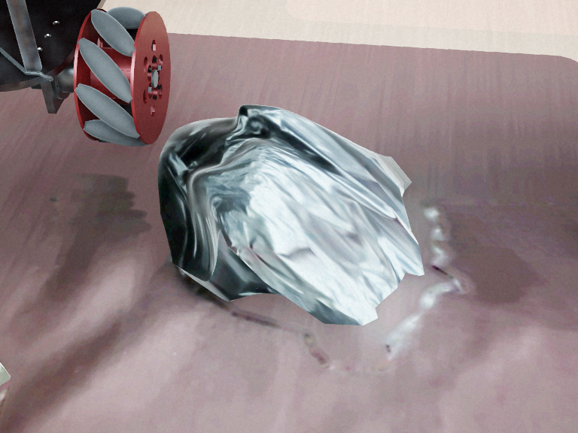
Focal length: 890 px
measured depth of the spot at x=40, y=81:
1.05 m.
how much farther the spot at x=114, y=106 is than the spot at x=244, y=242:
0.20 m.
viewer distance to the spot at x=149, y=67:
1.12 m.
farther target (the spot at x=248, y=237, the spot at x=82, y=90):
The spot at x=82, y=90.
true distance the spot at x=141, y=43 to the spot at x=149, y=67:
0.05 m.
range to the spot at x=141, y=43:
1.08 m.
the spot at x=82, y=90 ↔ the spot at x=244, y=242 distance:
0.33 m.
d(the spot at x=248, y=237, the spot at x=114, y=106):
0.31 m.
